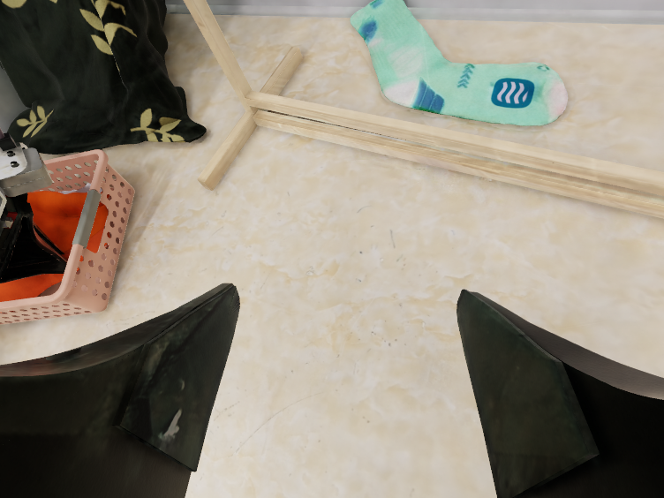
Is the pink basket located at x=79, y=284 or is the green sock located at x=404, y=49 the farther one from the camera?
Probably the green sock.
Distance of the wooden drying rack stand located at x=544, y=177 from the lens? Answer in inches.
Close to 16.0 in.
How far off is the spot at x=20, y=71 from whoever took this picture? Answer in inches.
Close to 26.4 in.
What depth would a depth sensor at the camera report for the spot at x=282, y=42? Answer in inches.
Close to 25.6 in.
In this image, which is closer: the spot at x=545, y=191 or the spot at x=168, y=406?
Going with the spot at x=168, y=406.
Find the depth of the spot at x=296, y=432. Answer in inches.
I'd say 14.6 in.
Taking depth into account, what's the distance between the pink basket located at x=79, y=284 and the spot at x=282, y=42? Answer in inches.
~19.3 in
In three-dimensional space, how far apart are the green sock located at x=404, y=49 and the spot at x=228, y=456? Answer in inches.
Around 22.4 in.
